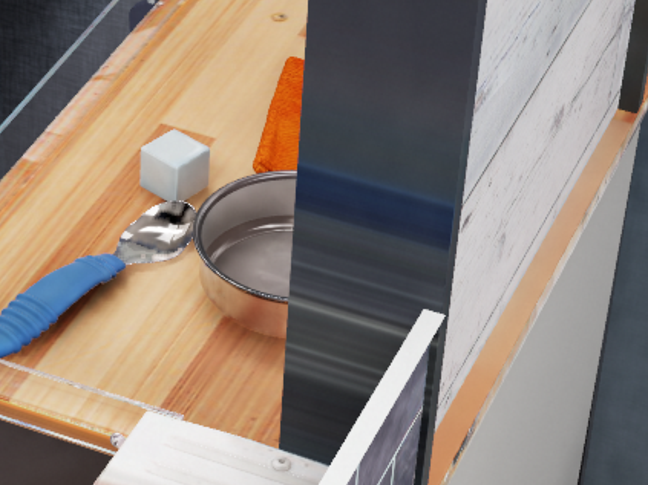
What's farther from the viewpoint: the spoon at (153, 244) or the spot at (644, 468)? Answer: The spot at (644, 468)
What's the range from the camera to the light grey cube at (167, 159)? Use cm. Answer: About 110.8 cm
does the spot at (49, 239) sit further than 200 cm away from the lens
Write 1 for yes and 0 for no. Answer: 0
